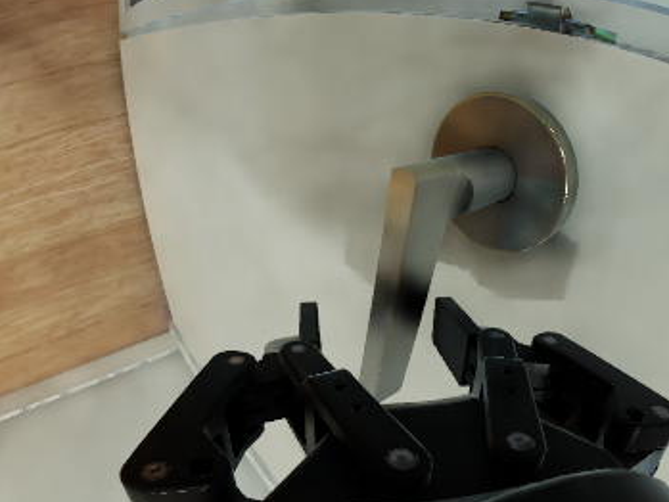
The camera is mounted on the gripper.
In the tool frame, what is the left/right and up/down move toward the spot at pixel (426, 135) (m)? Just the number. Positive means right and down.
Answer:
(0.029, -0.078)
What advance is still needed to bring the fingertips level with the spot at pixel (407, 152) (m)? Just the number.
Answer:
0.048
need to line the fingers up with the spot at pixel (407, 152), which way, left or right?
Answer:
right
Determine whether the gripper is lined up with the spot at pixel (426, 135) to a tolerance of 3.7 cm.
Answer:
no
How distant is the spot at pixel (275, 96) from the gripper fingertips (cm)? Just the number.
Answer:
19.6
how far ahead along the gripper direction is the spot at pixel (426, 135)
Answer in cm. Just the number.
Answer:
3.6
